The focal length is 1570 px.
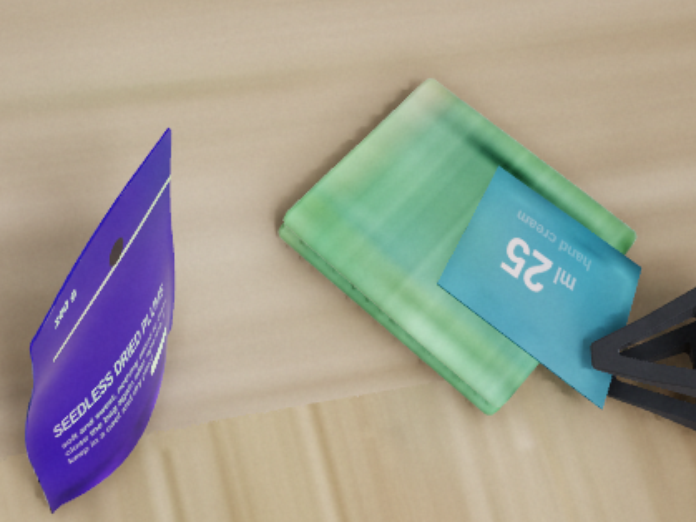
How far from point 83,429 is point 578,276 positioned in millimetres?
299

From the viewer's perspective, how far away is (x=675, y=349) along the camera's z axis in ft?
2.94

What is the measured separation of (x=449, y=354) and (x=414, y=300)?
3.6cm

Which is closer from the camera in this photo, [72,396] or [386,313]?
[72,396]

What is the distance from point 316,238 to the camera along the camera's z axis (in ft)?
2.85

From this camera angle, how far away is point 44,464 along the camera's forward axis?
75.5 cm

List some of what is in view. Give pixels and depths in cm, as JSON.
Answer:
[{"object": "purple package", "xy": [123, 364], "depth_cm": 76.8}, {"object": "teal sachet", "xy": [534, 260], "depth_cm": 89.1}, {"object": "folded green towel", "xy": [434, 168], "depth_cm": 90.6}]

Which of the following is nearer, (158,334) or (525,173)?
(158,334)

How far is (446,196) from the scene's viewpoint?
2.951 ft

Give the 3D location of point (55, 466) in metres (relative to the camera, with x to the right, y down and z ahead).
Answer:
(-0.142, 0.100, 0.766)

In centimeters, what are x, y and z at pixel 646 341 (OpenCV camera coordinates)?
(17.0, 4.6, 89.6)

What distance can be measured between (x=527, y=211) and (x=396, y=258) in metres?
0.09

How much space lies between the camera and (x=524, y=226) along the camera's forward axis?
0.90 meters

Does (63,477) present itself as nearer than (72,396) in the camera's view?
No

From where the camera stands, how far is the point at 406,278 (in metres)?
0.87

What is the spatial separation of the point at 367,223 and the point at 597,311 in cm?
13.9

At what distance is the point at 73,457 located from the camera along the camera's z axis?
77.3 cm

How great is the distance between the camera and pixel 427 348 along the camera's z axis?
0.86 metres
